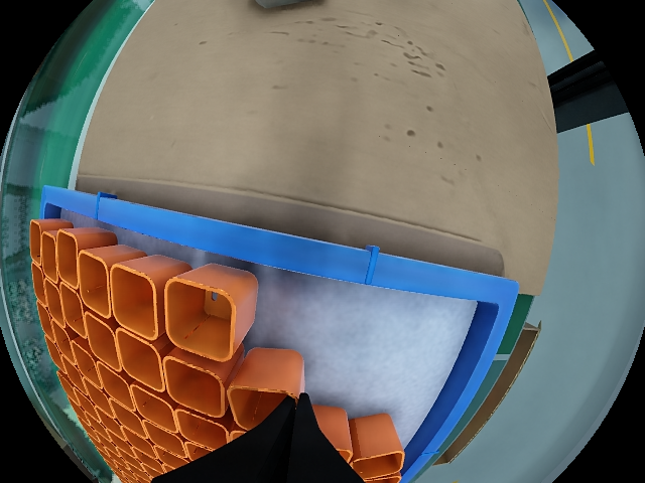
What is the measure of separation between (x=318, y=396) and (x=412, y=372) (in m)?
0.058

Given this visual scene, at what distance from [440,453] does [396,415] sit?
111 millimetres

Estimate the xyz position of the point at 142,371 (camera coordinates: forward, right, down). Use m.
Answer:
(0.084, -0.099, 0.071)

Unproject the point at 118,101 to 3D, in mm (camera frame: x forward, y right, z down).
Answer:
(98, -151, -104)

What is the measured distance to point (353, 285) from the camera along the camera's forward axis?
0.110 meters

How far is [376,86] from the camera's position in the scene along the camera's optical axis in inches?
4.01

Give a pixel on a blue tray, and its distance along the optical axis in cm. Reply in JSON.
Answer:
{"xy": [349, 334], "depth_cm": 11.2}

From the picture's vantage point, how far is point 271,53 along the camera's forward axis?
99 mm

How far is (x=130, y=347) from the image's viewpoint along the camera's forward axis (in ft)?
0.279

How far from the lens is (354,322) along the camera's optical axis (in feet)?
0.366

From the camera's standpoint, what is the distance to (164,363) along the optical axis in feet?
0.251

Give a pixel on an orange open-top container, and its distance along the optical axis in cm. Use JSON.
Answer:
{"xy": [207, 320], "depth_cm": 10.3}

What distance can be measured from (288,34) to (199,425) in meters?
0.245

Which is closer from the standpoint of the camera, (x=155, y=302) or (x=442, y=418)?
(x=155, y=302)

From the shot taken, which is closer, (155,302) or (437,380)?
(155,302)

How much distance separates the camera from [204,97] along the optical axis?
0.101 meters

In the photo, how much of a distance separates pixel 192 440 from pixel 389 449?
4.41 inches

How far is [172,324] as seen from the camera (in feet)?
0.257

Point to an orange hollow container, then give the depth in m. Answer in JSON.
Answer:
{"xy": [96, 294], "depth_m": 0.084}
